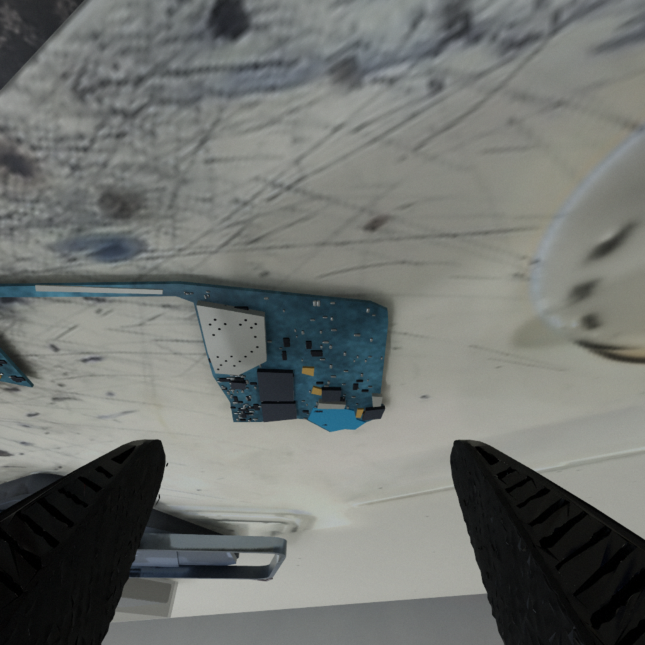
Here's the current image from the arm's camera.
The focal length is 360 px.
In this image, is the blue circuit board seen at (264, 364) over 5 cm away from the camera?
Yep

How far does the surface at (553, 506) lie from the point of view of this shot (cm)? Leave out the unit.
6.1

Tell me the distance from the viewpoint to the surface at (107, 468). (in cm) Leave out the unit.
6.8

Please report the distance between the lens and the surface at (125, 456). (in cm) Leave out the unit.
7.3

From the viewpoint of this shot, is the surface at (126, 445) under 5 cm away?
Nope

